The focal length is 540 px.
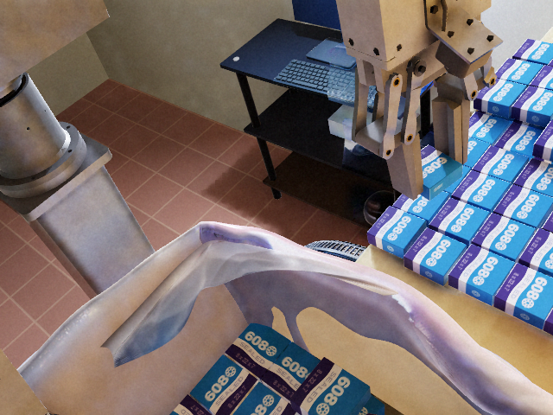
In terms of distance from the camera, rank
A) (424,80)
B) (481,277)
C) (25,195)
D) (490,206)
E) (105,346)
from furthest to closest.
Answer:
(25,195) → (490,206) → (481,277) → (424,80) → (105,346)

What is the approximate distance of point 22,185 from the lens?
72.0 centimetres

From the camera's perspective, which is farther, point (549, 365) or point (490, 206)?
point (490, 206)

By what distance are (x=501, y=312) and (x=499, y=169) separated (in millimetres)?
136

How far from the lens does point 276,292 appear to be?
34.6cm

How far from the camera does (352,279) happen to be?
0.251m

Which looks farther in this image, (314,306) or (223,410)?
(223,410)

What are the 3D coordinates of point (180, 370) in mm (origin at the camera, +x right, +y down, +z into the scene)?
(-66, 112, 369)

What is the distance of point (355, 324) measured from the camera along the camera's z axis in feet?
0.986

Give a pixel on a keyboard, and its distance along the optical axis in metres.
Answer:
(344, 90), 1.804 metres

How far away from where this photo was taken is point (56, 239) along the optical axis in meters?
0.783

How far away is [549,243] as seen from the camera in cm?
40.6

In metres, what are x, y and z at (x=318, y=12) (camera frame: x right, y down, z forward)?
(0.154, -0.714, 1.971)

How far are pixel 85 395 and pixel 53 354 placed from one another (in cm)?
3.9

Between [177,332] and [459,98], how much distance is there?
25.3 centimetres

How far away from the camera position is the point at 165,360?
352mm

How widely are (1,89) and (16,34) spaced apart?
7.1 cm

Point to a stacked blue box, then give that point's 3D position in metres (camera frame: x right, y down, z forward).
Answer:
(530, 69), at (0.248, -0.135, 0.525)

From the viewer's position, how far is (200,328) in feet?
1.209
